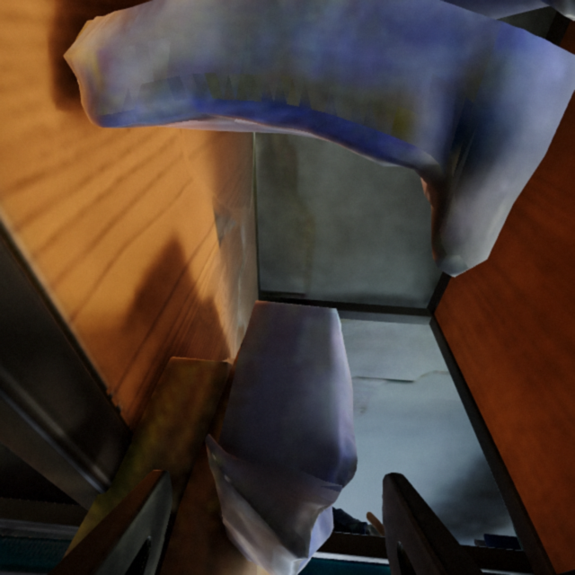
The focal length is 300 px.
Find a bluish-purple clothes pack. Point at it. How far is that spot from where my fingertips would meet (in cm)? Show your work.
Where the fingertips would meet: at (277, 484), depth ≈ 8.9 cm
Bluish-purple clothes pack: at (280, 465), depth ≈ 7.8 cm
Ahead = object depth − fingertip depth = 7.8 − 8.9 = -1.1 cm
Right of the fingertips ≈ 0.1 cm
Down from the fingertips ≈ -1.2 cm
Distance = √(ahead² + right² + down²) = √((-1.1)² + 0.1² + (-1.2)²) = 1.6 cm
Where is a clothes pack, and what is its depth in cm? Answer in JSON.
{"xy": [471, 120], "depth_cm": 4.4}
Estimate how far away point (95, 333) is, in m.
0.09
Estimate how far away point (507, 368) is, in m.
0.30
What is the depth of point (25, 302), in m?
0.07
